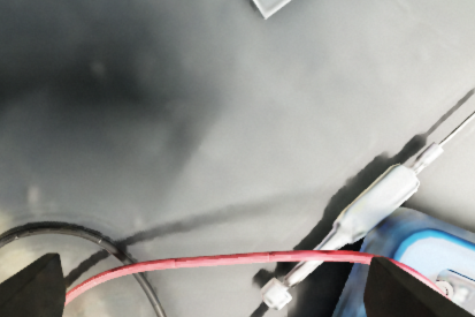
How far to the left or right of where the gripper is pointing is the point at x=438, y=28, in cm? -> 8.8 to the right
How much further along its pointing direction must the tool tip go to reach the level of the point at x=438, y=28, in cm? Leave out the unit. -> 9.8
